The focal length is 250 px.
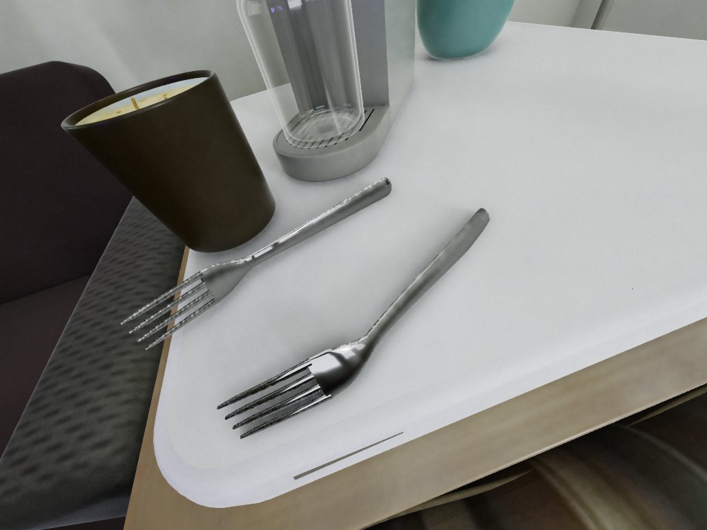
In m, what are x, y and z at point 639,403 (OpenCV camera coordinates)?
(0.150, 0.073, 0.131)

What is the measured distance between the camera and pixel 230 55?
1.941ft

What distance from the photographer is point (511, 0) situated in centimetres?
34.8

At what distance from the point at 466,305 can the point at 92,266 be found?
0.843 metres

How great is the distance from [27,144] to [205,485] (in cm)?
72.2

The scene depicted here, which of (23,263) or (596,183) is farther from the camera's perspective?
(23,263)

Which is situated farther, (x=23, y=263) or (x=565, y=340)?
(x=23, y=263)

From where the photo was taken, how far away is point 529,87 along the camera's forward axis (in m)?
0.289

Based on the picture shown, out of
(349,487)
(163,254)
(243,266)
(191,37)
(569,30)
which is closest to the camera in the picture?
(349,487)

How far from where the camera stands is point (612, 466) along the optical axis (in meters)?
0.133

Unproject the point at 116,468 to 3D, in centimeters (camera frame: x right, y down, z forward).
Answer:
(-18.0, 15.4, 18.9)

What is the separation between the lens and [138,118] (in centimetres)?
12.2

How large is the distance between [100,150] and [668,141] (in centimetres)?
37.9

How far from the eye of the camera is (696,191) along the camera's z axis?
155mm

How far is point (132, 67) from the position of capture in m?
0.559

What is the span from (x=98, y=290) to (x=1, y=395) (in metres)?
0.381

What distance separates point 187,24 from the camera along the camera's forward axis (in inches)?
21.18

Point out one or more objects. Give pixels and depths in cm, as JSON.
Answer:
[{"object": "clear glass jar", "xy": [311, 98], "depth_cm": 19.1}, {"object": "dark brown tapered cup", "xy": [213, 177], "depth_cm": 15.6}, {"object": "silver fork", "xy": [231, 275], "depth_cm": 16.5}, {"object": "coffee maker drip tray", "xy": [320, 172], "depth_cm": 22.8}]
